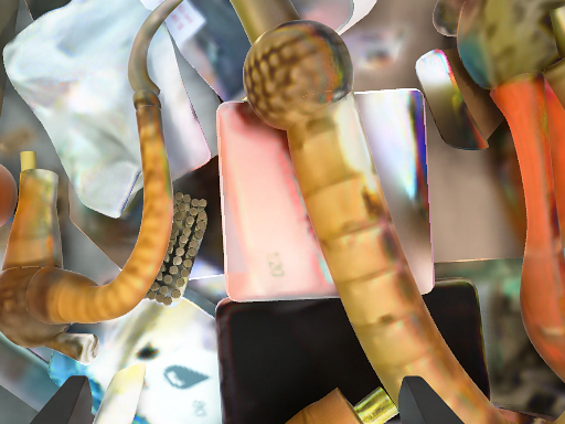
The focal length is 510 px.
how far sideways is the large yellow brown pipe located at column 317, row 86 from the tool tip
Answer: 1.4 in right
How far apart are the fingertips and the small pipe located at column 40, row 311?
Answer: around 7.0 in
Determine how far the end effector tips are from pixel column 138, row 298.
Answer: around 5.5 in
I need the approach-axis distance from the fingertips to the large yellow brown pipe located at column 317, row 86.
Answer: around 5.8 in
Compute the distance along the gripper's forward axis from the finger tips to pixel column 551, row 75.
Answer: around 7.3 in
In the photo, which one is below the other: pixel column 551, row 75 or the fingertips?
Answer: the fingertips
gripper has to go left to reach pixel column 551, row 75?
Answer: no
